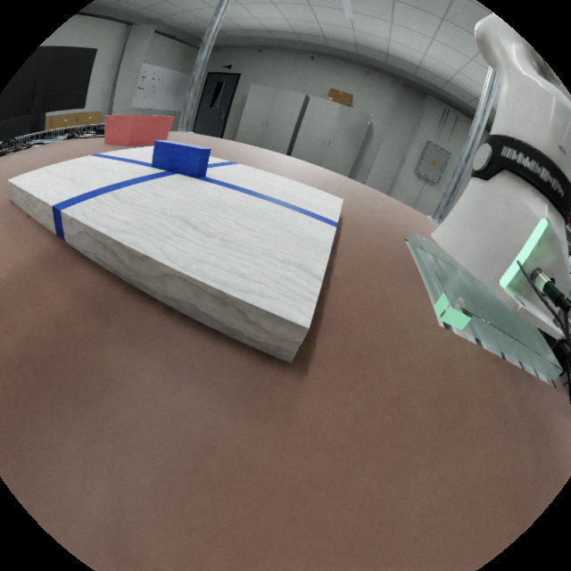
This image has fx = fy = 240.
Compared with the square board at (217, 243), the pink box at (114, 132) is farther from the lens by 0.243 metres.
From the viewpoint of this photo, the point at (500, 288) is 0.143 metres away.
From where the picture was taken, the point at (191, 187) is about 0.151 metres away.
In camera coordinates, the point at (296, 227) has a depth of 0.140 metres.
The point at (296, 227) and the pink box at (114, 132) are 0.521 metres apart.
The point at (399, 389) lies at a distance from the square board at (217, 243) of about 0.102 metres.
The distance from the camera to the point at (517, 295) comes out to 0.145 metres.
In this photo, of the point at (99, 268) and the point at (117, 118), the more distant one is the point at (117, 118).
